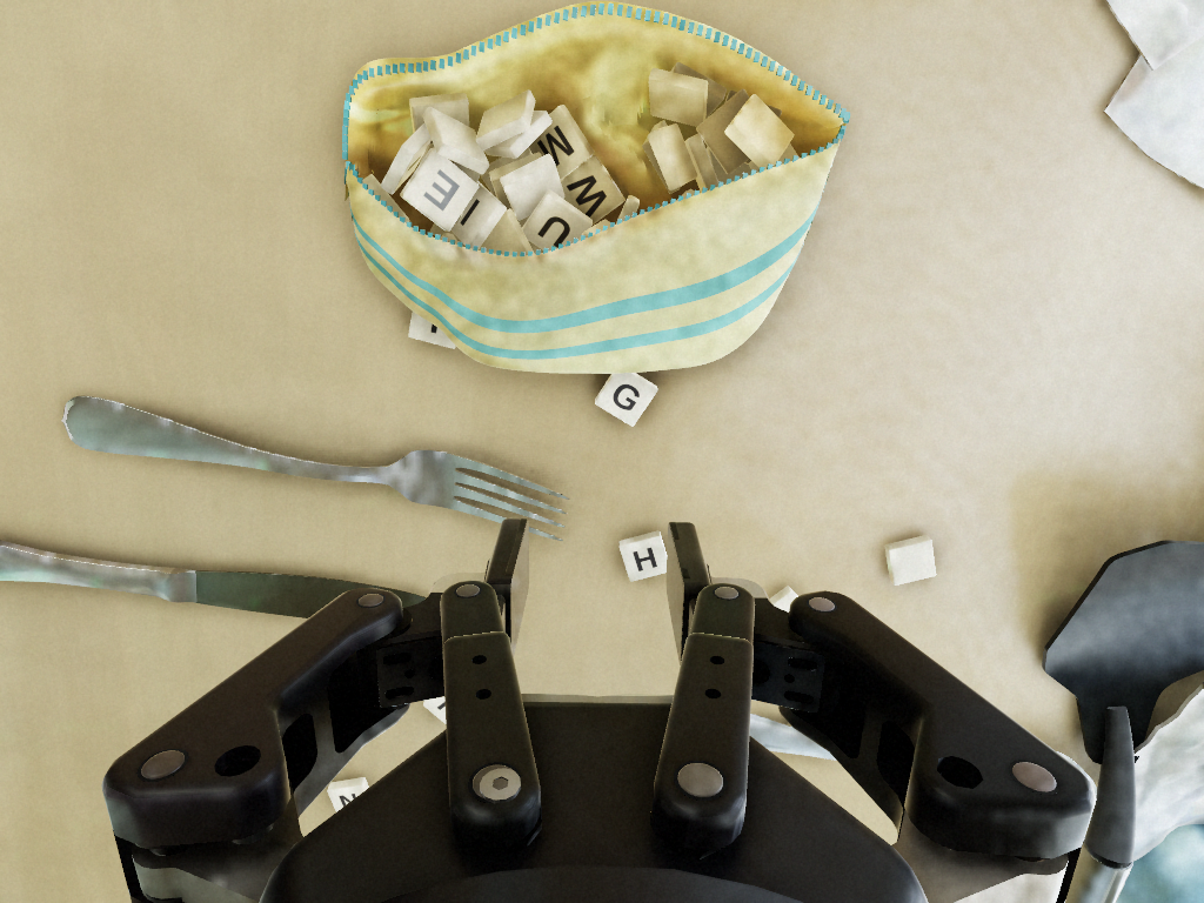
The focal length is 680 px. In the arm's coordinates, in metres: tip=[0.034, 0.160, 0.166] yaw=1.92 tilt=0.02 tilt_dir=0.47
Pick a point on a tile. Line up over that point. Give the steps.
Tile: at (454, 189)
Spot straight below the gripper: (601, 439)
Gap right in the image ≈ -0.048 m
Gap up in the image ≈ 0.098 m
Image right, in the arm's axes = (cos(yaw), sin(yaw)) = (cos(1.92), sin(1.92)) = (-0.342, 0.940)
Image up, in the arm's axes = (-sin(yaw), cos(yaw)) = (-0.940, -0.342)
Move = gap right × image right + gap up × image up = -0.048 × (-0.342, 0.940) + 0.098 × (-0.940, -0.342) = (-0.076, -0.079) m
Goal = tip + move = (0.034, 0.160) + (-0.076, -0.079) = (-0.042, 0.081) m
Length of the move = √((-0.076)² + (-0.079)²) = 0.110 m
Lined up before the move (within 0.02 m)? 0.110 ≥ 0.02, so no
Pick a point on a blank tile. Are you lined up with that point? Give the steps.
Blank tile: at (910, 564)
Spot straight below the gripper: (601, 439)
Gap right in the image ≈ 0.136 m
Gap up in the image ≈ -0.056 m
Image right, in the arm's axes = (cos(yaw), sin(yaw)) = (cos(1.92), sin(1.92)) = (-0.342, 0.940)
Image up, in the arm's axes = (-sin(yaw), cos(yaw)) = (-0.940, -0.342)
Move = gap right × image right + gap up × image up = 0.136 × (-0.342, 0.940) + (-0.056) × (-0.940, -0.342) = (0.006, 0.147) m
Goal = tip + move = (0.034, 0.160) + (0.006, 0.147) = (0.040, 0.307) m
Length of the move = √(0.006² + 0.147²) = 0.147 m
Lined up (within 0.02 m)? 0.147 ≥ 0.02, so no
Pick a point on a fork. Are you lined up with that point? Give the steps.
Fork: at (416, 482)
Spot straight below the gripper: (601, 439)
Gap right in the image ≈ -0.078 m
Gap up in the image ≈ -0.017 m
Image right, in the arm's axes = (cos(yaw), sin(yaw)) = (cos(1.92), sin(1.92)) = (-0.342, 0.940)
Image up, in the arm's axes = (-sin(yaw), cos(yaw)) = (-0.940, -0.342)
Move = gap right × image right + gap up × image up = -0.078 × (-0.342, 0.940) + (-0.017) × (-0.940, -0.342) = (0.043, -0.068) m
Goal = tip + move = (0.034, 0.160) + (0.043, -0.068) = (0.077, 0.092) m
Length of the move = √(0.043² + (-0.068)²) = 0.080 m
Lined up (within 0.02 m)? 0.080 ≥ 0.02, so no
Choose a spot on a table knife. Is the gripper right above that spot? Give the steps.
Table knife: at (300, 589)
Spot straight below the gripper: (601, 439)
Gap right in the image ≈ -0.136 m
Gap up in the image ≈ -0.070 m
Image right, in the arm's axes = (cos(yaw), sin(yaw)) = (cos(1.92), sin(1.92)) = (-0.342, 0.940)
Image up, in the arm's axes = (-sin(yaw), cos(yaw)) = (-0.940, -0.342)
Move = gap right × image right + gap up × image up = -0.136 × (-0.342, 0.940) + (-0.070) × (-0.940, -0.342) = (0.112, -0.104) m
Goal = tip + move = (0.034, 0.160) + (0.112, -0.104) = (0.146, 0.056) m
Length of the move = √(0.112² + (-0.104)²) = 0.153 m
Lined up (within 0.02 m)? 0.153 ≥ 0.02, so no
